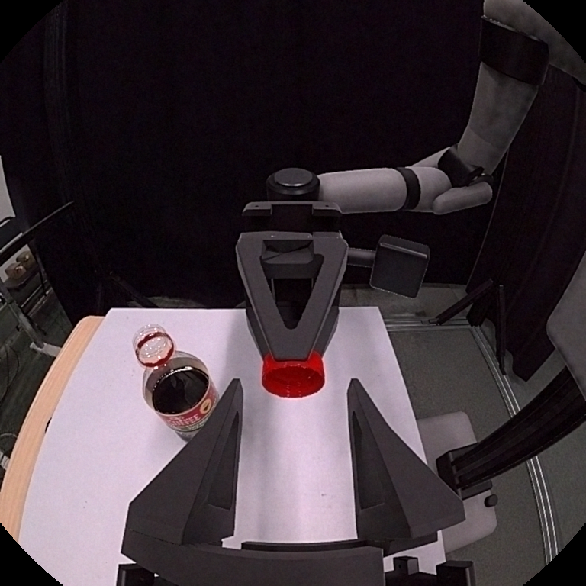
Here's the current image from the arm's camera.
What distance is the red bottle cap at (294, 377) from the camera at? ~128 millimetres.
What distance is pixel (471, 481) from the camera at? ~382 millimetres.
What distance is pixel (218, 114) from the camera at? ~767 millimetres.
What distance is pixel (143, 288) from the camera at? ~1344 millimetres.
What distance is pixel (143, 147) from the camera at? ~858 millimetres.
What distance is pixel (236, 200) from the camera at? ~1057 millimetres.
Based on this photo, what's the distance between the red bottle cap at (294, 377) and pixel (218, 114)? ~992 millimetres.
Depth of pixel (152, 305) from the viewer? ~1271 millimetres.
